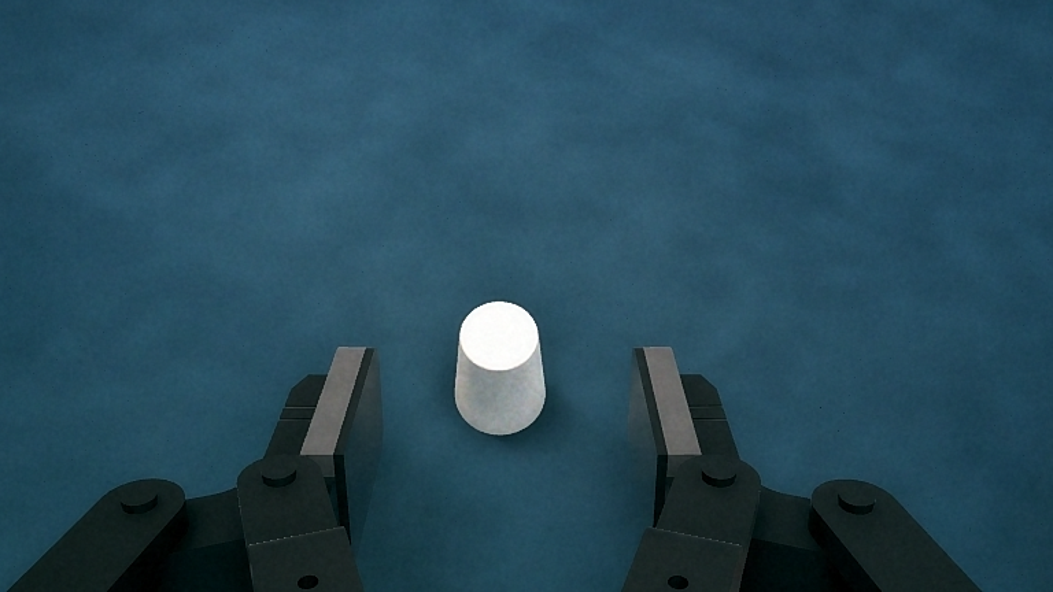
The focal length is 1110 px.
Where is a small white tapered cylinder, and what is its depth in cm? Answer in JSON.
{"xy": [487, 377], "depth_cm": 21.5}
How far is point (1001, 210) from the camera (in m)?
0.265
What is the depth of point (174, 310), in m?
0.249
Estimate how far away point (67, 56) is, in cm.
28.6
